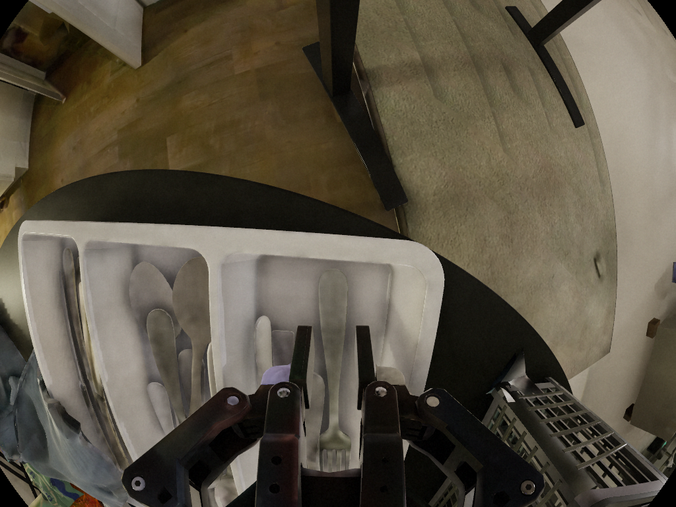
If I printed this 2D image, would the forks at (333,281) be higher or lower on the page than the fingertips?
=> higher
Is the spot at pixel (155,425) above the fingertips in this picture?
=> no
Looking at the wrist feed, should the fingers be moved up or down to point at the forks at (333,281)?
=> up
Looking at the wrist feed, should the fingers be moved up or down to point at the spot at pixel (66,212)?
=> up
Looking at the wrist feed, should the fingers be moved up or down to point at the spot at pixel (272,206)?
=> up
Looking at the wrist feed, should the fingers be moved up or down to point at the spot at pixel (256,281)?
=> up
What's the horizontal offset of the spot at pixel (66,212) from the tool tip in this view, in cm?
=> left: 22.6 cm
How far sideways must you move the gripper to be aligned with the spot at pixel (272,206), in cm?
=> left: 3.5 cm
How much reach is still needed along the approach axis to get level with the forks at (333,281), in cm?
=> 2.4 cm
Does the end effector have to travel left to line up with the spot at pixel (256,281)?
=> yes
